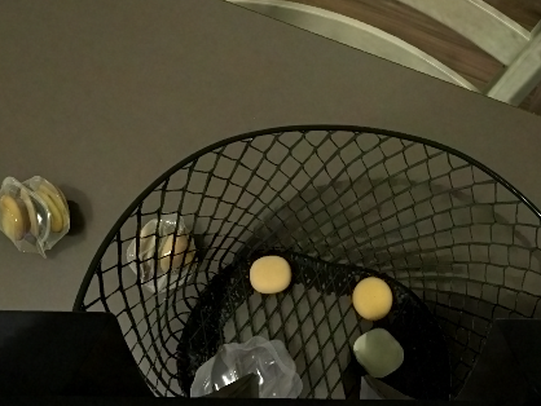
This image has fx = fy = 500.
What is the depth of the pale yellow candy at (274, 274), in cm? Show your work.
True size ≈ 2.3 cm
Edge pixels: (250, 274), (291, 274)
Size in the image = 291 - 250 = 41 px
Distance = focal length × true size / size in the image = 500 × 2.3 / 41 = 28.0 cm
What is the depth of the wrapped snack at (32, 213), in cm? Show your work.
True size ≈ 4.0 cm
Edge pixels: (1, 188), (61, 237)
Size in the image = √((61 - 1)² + (237 - 188)²) = 77 px
Distance = focal length × true size / size in the image = 500 × 4.0 / 77 = 26.0 cm
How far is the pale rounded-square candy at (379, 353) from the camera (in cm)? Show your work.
True size ≈ 2.6 cm
Edge pixels: (361, 335), (395, 369)
Size in the image = √((395 - 361)² + (369 - 335)²) = 48 px
Distance = focal length × true size / size in the image = 500 × 2.6 / 48 = 27.1 cm
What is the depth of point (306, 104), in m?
0.35
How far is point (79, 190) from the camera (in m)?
0.30
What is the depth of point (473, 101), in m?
0.37
